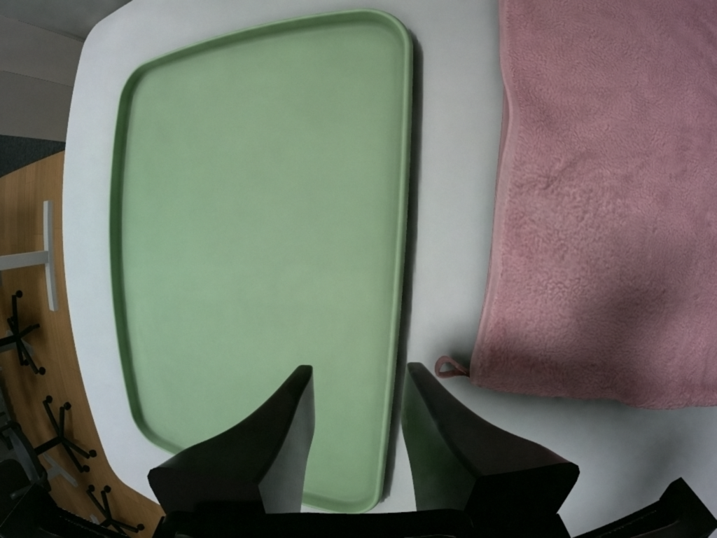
Question: Can you tell if the point at (338, 110) is closer to the camera than the point at (522, 255)? Reply YES or NO.
Answer: NO

Question: Is it the case that the point at (220, 281) is closer to the camera than the point at (669, 189)? Reply YES or NO.
Answer: NO

Question: The point at (145, 367) nearer to the lens than the point at (318, 385)? Reply YES or NO.
Answer: NO

Question: depth from camera for the point at (484, 67)
(in inches)
Answer: approx. 7.0 inches

